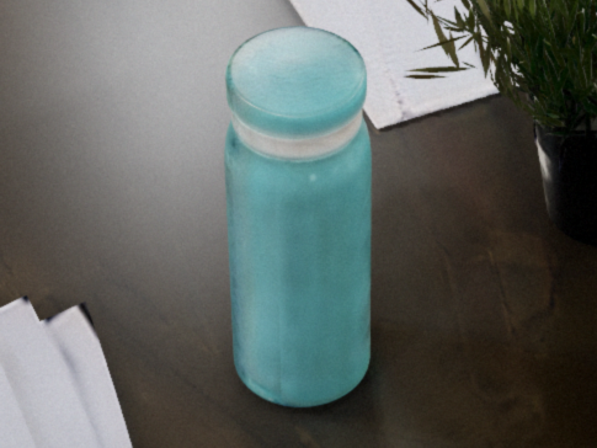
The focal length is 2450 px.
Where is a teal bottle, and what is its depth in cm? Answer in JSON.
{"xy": [298, 288], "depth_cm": 116.7}
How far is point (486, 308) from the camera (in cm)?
128.1
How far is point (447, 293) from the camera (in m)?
1.288
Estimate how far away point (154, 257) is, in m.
1.304
